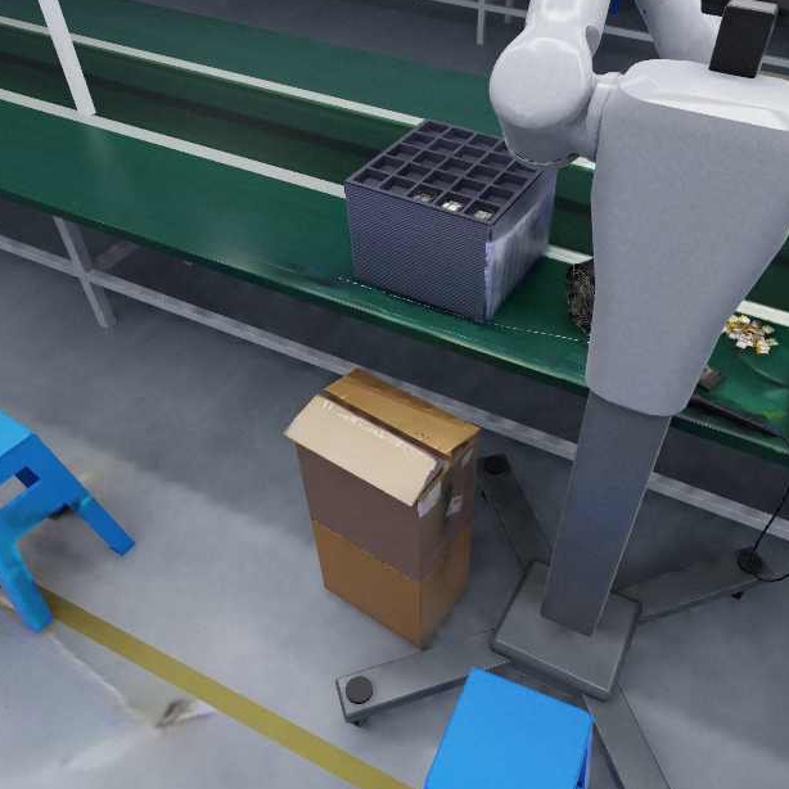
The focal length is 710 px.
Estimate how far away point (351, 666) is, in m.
1.65
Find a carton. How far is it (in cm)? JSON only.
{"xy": [395, 594], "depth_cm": 156.7}
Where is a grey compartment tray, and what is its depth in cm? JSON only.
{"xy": [488, 186], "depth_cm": 124.1}
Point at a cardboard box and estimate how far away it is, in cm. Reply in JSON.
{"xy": [397, 463], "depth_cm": 128.8}
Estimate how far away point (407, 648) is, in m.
1.69
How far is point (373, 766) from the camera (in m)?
1.51
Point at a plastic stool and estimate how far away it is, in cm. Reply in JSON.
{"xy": [522, 753], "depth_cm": 109.6}
